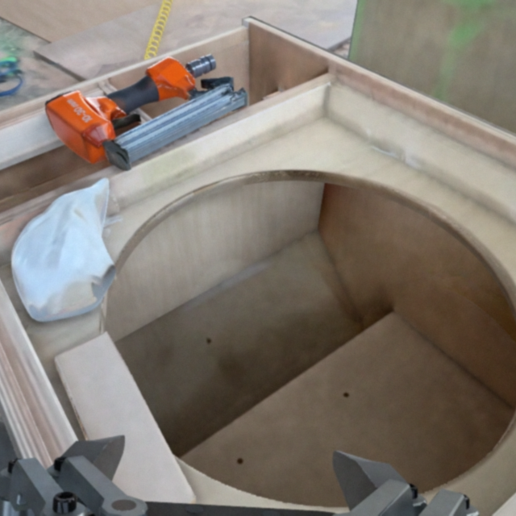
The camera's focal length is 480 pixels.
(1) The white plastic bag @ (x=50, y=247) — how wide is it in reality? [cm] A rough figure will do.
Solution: Somewhere near 10 centimetres.
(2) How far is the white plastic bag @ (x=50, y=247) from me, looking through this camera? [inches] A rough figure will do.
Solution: 20 inches.
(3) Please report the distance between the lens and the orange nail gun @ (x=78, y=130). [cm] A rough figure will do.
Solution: It's roughly 59 centimetres from the lens.
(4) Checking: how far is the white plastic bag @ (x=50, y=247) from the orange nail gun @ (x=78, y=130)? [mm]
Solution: It comes to 170 millimetres.
